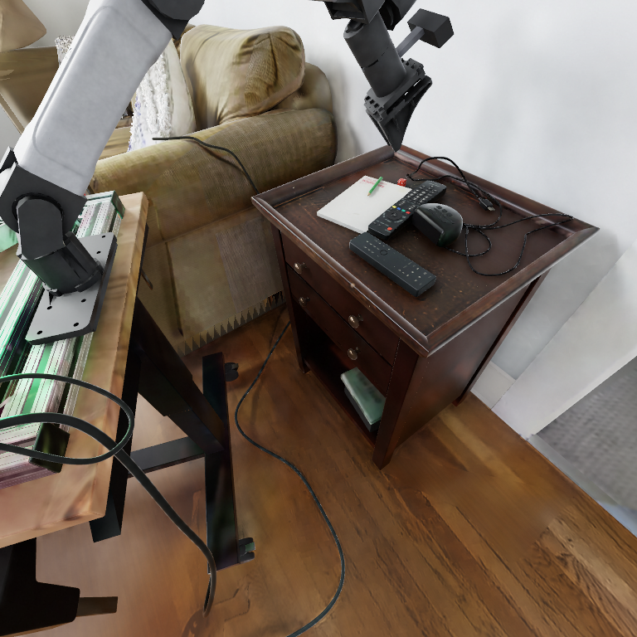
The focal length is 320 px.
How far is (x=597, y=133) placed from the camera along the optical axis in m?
0.527

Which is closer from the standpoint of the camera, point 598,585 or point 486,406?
point 598,585

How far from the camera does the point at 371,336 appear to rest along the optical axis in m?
0.581

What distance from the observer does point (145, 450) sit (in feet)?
3.037

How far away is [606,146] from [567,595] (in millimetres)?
989

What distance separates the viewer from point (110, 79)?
0.318m

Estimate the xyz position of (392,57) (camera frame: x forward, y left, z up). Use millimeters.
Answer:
(494, -116, 406)

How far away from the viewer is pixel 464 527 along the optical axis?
33.89 inches

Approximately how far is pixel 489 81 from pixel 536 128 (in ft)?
0.434

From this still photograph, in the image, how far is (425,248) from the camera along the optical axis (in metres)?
0.584

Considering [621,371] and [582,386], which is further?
[621,371]

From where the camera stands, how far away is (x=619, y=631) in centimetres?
72.0

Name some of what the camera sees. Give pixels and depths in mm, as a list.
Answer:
- black remote [428,193]: 655 mm

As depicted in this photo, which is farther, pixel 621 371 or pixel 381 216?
pixel 621 371

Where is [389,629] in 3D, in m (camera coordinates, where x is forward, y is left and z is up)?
(0.744, -0.166, -0.730)

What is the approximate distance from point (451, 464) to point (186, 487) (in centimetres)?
81.1

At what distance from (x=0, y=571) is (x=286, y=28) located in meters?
1.154

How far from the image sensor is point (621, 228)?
1.840ft
